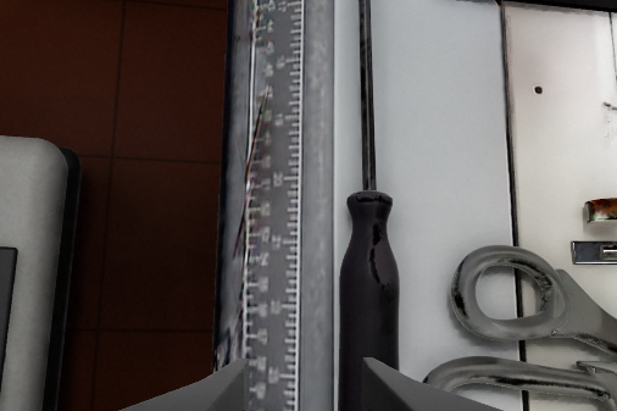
For the fingertips to be even with the spot at pixel (532,401), the arm must advance 8 cm.
The orange bobbin sits 16 cm from the gripper's fingertips.
When the black screwdriver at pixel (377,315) and the large grey scissors at (560,318) are compared by distance to the fingertips, the closer is the black screwdriver.
The distance separating the spot at pixel (578,282) from the fingertips is 16 cm.
Getting the TCP in line with the spot at pixel (532,401) takes 9 cm right and 6 cm down.
Relative to the jaws, the side-to-side position of the spot at pixel (465,259) is 6 cm right.
